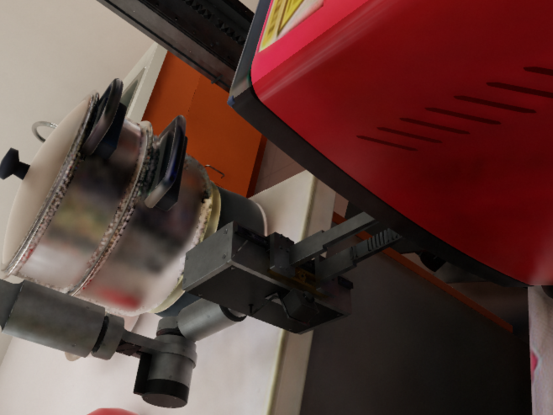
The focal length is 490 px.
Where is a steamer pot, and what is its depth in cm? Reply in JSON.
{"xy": [150, 215], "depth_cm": 63.1}
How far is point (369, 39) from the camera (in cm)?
19.6
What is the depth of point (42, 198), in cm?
58.4
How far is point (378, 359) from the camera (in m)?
0.780
